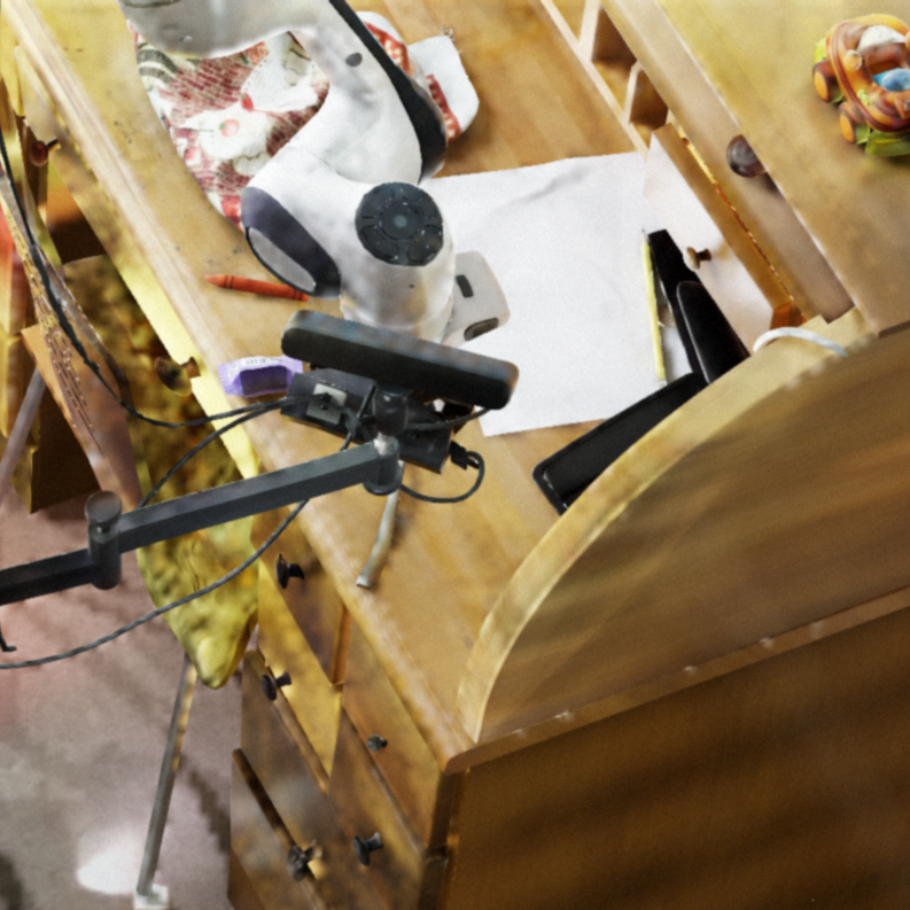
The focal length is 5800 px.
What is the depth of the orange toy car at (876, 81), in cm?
456.8
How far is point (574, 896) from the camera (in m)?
4.972
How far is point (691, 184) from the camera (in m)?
4.721
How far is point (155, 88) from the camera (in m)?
5.018
